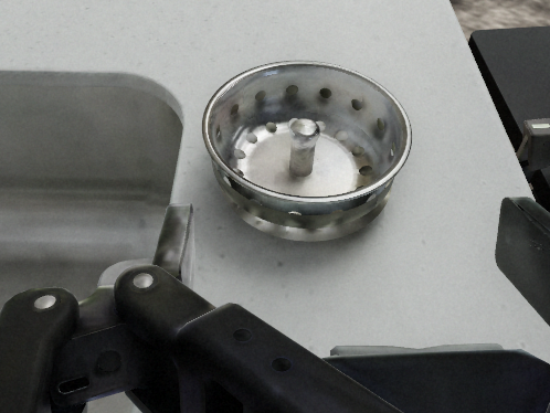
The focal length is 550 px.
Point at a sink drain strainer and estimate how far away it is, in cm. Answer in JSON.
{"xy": [262, 151], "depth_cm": 24.5}
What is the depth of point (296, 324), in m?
0.191
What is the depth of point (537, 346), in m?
0.182
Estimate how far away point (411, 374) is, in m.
0.088
